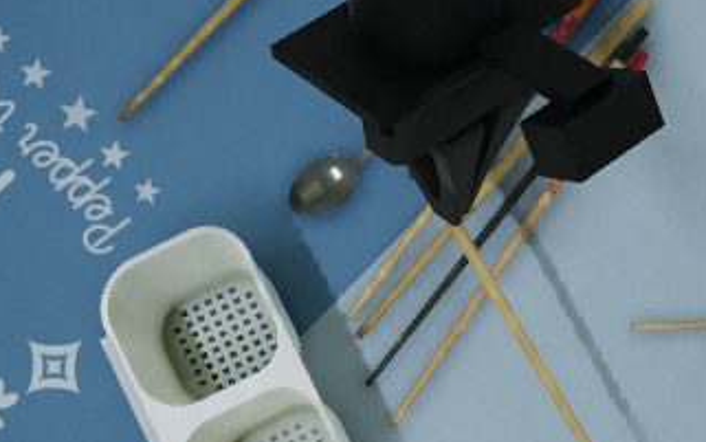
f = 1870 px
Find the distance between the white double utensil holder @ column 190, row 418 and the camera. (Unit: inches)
33.2 inches
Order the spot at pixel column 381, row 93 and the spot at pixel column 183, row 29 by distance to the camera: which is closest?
the spot at pixel column 381, row 93
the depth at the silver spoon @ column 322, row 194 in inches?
38.3 inches
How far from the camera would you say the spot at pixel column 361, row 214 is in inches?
38.3 inches
